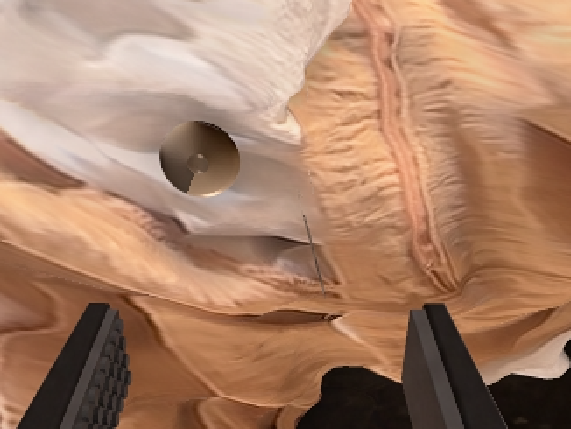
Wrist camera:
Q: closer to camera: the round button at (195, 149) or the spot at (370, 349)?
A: the round button at (195, 149)
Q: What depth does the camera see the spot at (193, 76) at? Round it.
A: 16 cm
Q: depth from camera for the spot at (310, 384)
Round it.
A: 25 cm
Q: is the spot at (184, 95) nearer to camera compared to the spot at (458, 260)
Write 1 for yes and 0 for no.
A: 1
